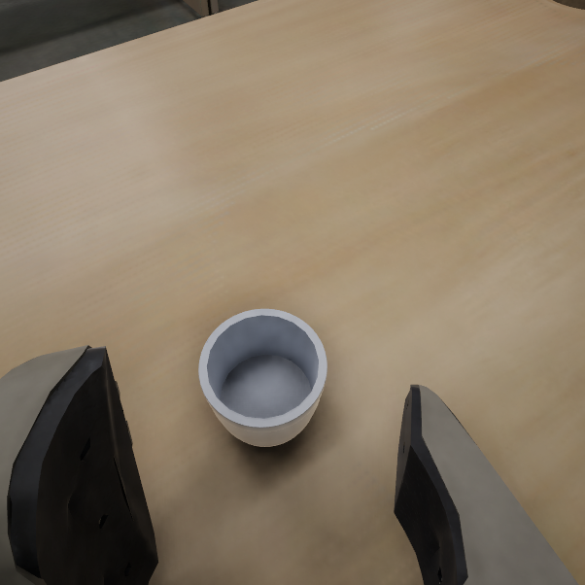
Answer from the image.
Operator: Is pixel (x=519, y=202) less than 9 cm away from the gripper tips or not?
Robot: No
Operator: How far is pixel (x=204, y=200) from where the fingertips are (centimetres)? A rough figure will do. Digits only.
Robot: 9
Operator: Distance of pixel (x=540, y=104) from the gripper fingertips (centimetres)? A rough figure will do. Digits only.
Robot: 18
